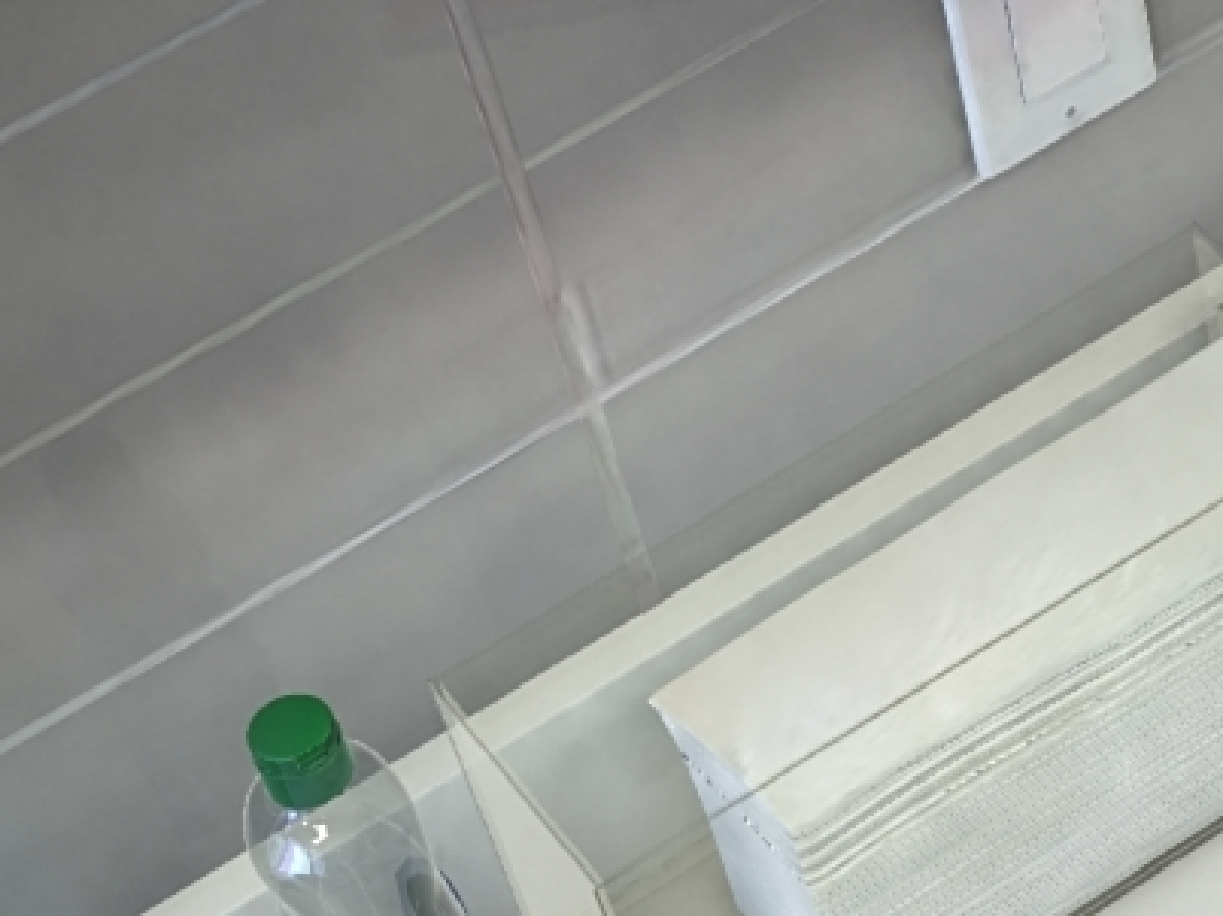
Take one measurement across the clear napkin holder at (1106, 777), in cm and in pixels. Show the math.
True size ≈ 19.0 cm
Opposite edges: (823, 443), (1103, 909)
Size in pixels = √((1103 - 823)² + (909 - 443)²) = 544 px
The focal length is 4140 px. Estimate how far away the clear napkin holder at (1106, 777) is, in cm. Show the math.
Distance = focal length × true size / size in pixels = 4140 × 19.0 / 544 = 144.6 cm
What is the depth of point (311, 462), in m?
1.285
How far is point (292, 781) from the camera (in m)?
1.239
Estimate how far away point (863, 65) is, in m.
1.314
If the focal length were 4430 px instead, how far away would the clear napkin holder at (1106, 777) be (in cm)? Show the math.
Distance = focal length × true size / size in pixels = 4430 × 19.0 / 544 = 154.7 cm
